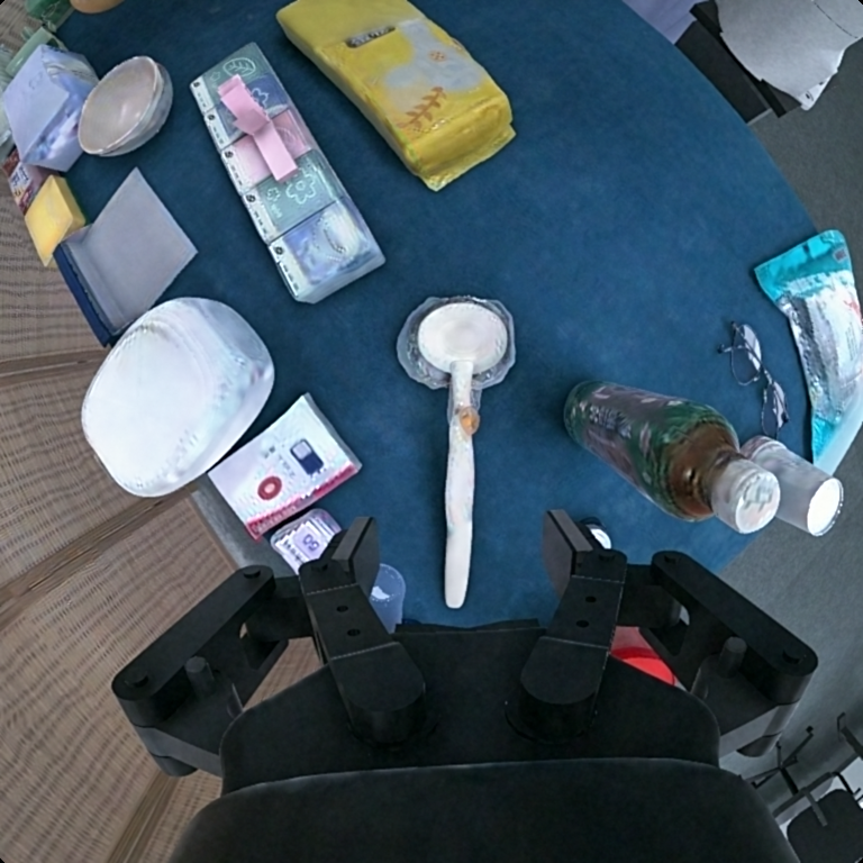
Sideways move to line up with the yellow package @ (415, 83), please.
Left: 3.0 centimeters

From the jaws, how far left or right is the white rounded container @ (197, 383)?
Left: 16.6 centimeters

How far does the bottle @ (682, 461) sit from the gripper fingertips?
11.2 centimeters

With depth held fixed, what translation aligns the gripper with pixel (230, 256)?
Left: 20.8 centimeters, up: 16.8 centimeters

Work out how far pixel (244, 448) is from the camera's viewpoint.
35.9 centimeters

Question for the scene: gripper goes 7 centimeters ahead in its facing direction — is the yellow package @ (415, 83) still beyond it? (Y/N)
Y

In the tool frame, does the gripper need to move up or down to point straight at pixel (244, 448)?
Down

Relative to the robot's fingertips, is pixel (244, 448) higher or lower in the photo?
Higher

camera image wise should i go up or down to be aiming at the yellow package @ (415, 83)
Up

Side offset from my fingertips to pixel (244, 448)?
Left: 19.1 centimeters

